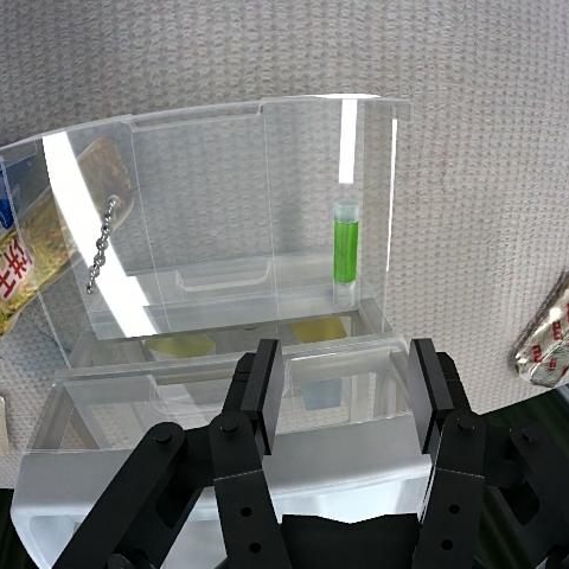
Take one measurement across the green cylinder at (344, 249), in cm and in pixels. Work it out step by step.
Physical size ≈ 7.1 cm
Edges: (341, 309), (347, 200)
Size in pixels = √((347 − 341)² + (309 − 200)²) = 109 px
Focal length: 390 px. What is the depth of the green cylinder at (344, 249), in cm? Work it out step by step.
Depth = focal length × physical size / size in pixels = 390 × 7.1 / 109 = 25.4 cm
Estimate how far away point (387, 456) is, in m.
0.152
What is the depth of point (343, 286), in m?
0.248
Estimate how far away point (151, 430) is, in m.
0.096
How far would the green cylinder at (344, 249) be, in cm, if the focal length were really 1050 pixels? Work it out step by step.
Depth = focal length × physical size / size in pixels = 1050 × 7.1 / 109 = 68.4 cm
